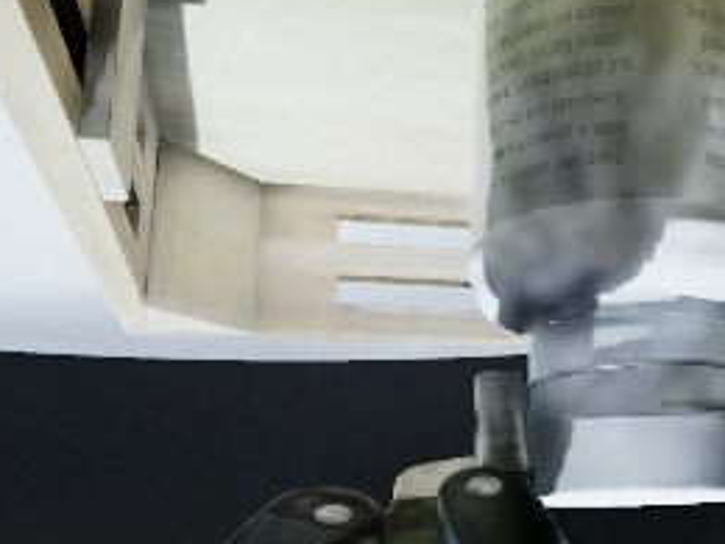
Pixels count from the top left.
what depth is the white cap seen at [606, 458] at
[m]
approx. 0.14 meters
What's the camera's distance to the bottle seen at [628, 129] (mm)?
approx. 149 millimeters
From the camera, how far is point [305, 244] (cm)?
approx. 32 centimeters
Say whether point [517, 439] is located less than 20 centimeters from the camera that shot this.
yes
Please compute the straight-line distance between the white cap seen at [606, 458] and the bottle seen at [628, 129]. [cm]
approx. 5 centimeters
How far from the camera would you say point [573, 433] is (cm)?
approx. 15 centimeters
